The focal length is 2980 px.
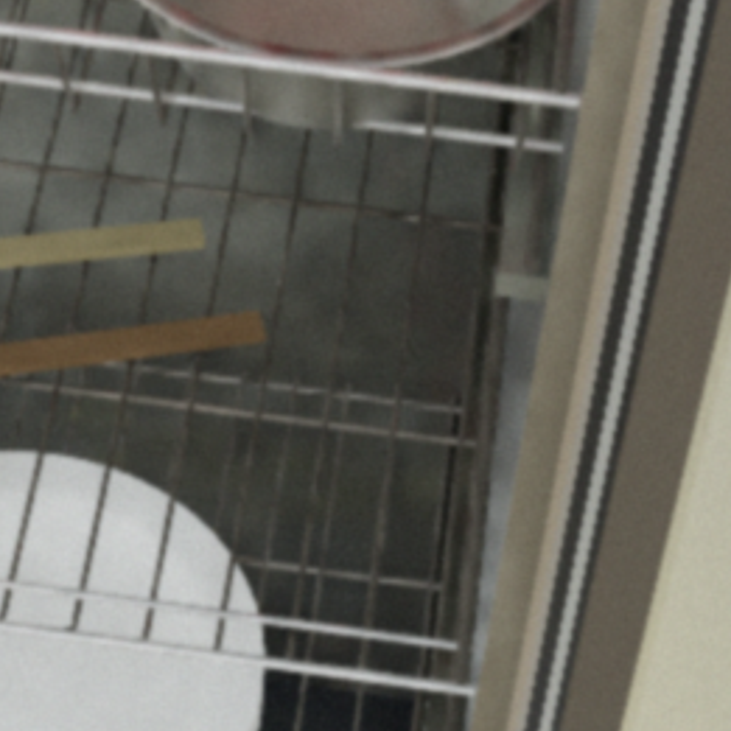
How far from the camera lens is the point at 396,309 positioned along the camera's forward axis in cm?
143.9

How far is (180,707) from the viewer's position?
1.272 m

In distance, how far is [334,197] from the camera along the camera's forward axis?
54.55 inches

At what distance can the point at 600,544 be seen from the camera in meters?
0.830

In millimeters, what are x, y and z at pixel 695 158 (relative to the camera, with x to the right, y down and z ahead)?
(79, -50, 717)

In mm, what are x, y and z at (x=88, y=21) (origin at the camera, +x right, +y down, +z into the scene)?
(-123, -153, 1319)

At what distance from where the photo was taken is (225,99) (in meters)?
0.863

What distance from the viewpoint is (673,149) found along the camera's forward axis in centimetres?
72.3

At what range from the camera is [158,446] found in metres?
1.537

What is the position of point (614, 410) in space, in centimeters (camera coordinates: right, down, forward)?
(6.7, 1.2, 79.9)

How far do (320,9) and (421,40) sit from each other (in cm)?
3.3

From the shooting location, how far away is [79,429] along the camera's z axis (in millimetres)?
1534

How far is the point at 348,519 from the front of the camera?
156.5cm
